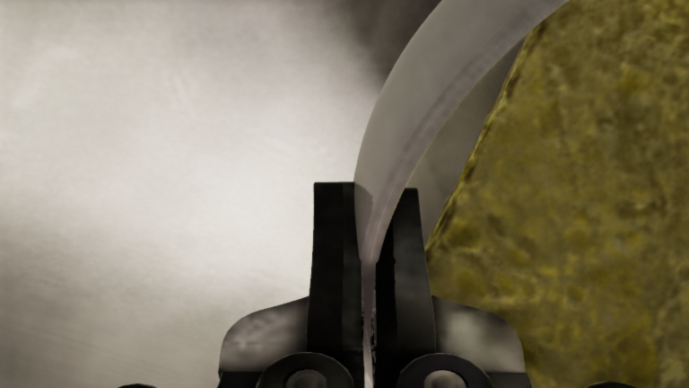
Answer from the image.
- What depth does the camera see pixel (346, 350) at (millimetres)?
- 102 millimetres
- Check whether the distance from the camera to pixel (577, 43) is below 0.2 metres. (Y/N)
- Y
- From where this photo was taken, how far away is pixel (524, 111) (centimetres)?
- 13.7 centimetres
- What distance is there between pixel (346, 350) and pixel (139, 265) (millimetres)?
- 106 millimetres
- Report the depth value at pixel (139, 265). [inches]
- 7.7 inches
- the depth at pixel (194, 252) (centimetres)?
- 19.6 centimetres
